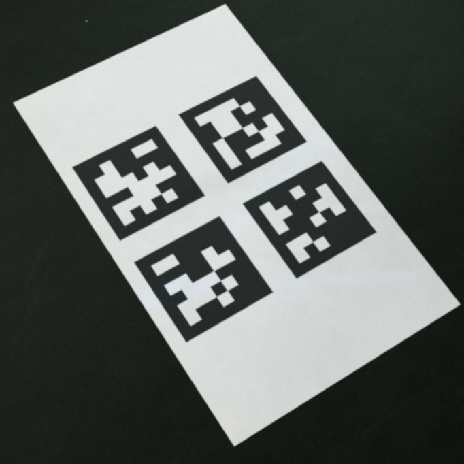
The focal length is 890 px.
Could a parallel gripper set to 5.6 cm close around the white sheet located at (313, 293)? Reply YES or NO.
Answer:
NO
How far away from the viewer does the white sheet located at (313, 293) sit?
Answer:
Its depth is about 42.1 cm.
